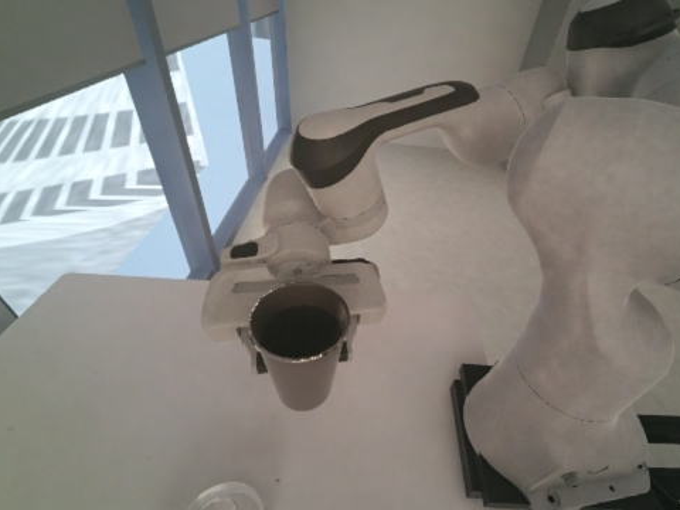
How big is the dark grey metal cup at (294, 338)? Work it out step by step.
True size ≈ 12.2 cm
Edges: (278, 396), (311, 282)
Apparent size = sqrt((311 - 278)^2 + (396 - 282)^2) = 119 px
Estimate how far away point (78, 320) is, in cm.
53.0
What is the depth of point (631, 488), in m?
0.388
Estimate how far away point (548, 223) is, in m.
0.234
